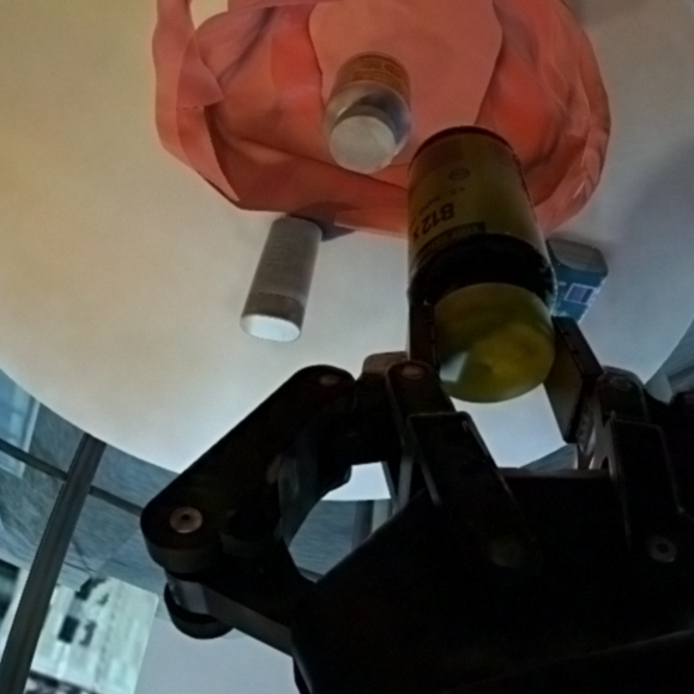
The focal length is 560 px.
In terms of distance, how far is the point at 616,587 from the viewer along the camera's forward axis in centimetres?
7.3

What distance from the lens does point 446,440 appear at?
9.6cm

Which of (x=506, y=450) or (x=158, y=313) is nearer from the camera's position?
(x=158, y=313)

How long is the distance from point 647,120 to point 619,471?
38.2 centimetres

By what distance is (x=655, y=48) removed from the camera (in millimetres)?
317

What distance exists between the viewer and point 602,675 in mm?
38

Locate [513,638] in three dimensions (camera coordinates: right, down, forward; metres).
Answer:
(0.022, 0.040, 0.067)

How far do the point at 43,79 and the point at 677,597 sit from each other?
1.652 ft

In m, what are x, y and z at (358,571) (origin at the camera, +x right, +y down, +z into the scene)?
(0.002, 0.033, 0.078)

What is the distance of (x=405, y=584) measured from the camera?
0.249ft

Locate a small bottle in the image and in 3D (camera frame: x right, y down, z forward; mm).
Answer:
(277, 273), at (-53, -55, 417)

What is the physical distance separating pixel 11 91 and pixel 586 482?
1.659 feet

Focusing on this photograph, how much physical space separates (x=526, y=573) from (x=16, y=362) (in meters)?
0.779

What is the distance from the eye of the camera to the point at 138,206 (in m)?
0.473

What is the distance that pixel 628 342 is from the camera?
21.30 inches

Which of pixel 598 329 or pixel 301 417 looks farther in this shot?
pixel 598 329

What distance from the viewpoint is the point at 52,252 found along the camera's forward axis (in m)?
0.524

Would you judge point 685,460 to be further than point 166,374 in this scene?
No
